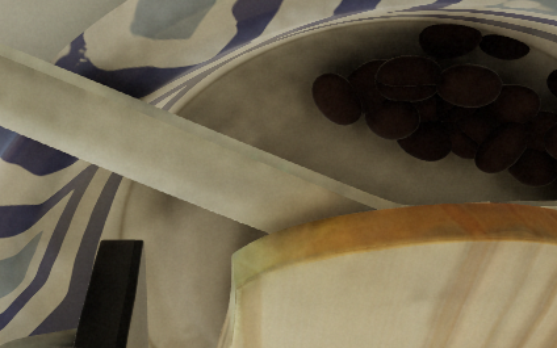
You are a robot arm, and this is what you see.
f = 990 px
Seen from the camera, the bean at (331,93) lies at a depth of 16.4 centimetres.
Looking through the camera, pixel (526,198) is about 18.3 centimetres away.
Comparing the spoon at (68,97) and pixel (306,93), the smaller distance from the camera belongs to the spoon at (68,97).
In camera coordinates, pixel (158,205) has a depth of 18.2 centimetres.
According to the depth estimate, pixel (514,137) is 16.9 centimetres from the camera.
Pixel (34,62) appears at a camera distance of 12.1 centimetres.
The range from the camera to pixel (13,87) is 12.0 centimetres.
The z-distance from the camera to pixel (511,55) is 16.6 centimetres.
